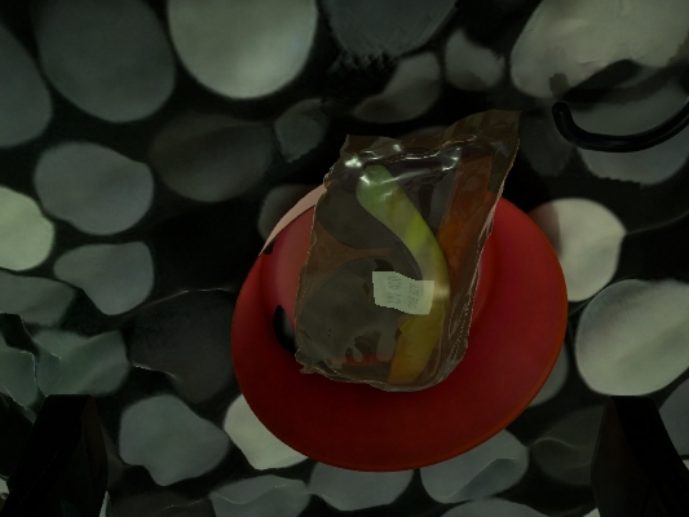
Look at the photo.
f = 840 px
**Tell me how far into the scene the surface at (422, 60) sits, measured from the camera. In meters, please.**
0.252 meters, roughly.

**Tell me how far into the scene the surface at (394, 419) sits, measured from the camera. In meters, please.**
0.335 meters, roughly.

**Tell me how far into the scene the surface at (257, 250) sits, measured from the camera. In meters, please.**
0.315 meters, roughly.

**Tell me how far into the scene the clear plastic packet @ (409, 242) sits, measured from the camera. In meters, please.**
0.252 meters, roughly.

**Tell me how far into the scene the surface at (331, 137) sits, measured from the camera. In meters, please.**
0.282 meters, roughly.

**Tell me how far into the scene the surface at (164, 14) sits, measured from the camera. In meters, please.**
0.247 meters, roughly.

